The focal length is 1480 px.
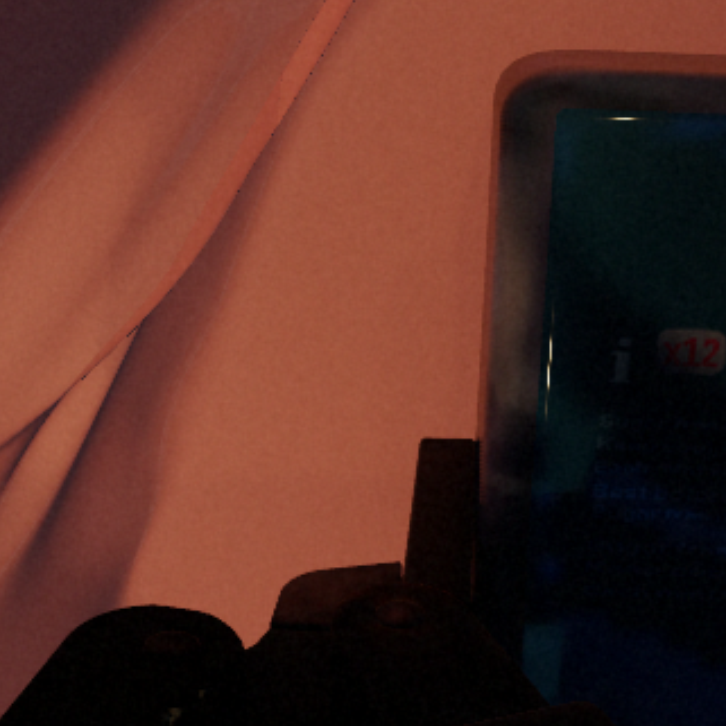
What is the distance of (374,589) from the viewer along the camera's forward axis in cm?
12.4

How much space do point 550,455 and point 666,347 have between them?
0.55 inches

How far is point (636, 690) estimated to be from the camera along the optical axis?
13.5 centimetres

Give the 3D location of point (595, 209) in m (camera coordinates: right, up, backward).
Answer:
(0.020, 0.013, -0.124)

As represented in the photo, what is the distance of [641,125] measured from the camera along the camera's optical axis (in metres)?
0.12

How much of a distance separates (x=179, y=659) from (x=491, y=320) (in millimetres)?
42

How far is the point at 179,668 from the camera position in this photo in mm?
112

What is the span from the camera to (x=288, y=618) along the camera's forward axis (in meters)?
0.13

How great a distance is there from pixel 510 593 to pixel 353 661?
25 millimetres

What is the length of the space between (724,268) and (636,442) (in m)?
0.02

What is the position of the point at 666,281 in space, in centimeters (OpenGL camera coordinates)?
(2.6, 0.7, -12.5)

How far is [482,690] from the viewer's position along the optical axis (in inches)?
4.30

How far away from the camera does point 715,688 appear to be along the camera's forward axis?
0.14 m

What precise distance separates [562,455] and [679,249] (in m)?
0.02

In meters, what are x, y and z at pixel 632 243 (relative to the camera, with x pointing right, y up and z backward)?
(0.023, 0.010, -0.125)

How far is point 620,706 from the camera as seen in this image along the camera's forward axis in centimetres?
13.6

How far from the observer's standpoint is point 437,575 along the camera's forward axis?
13.1cm
